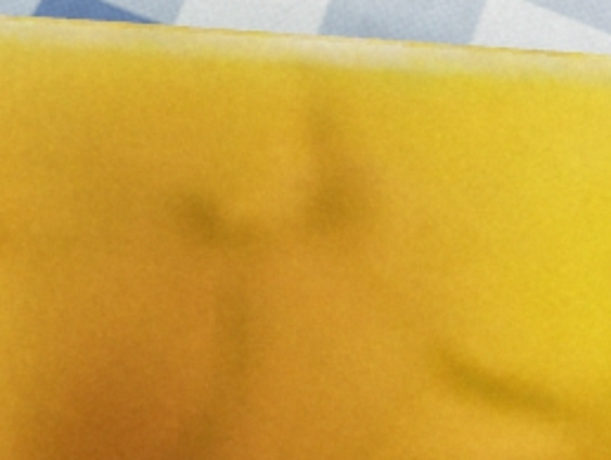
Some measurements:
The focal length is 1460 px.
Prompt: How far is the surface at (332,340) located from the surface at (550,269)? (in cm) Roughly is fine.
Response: Approx. 2 cm.

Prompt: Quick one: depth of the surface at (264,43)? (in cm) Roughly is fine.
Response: Approx. 15 cm.

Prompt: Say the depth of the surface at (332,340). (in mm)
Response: Approx. 142 mm.

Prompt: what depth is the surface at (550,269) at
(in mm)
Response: Approx. 147 mm.

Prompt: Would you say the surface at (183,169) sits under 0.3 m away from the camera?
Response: Yes.

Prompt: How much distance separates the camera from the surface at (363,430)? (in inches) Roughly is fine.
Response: Approx. 5 in.

